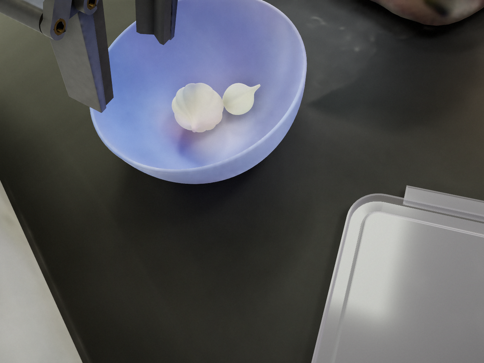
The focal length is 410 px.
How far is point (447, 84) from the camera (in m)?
0.312
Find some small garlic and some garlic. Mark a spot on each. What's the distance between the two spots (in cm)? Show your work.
Small garlic: at (241, 94), depth ≈ 31.0 cm
Garlic: at (205, 113), depth ≈ 30.3 cm
Offset in the image plane ≈ 3.1 cm
Depth offset = 31.0 − 30.3 = 0.7 cm
Straight-line distance = √(offset in the image plane² + depth offset²) = √(3.1² + 0.7²) = 3.2 cm
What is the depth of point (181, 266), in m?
0.290
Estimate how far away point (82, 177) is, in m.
0.341
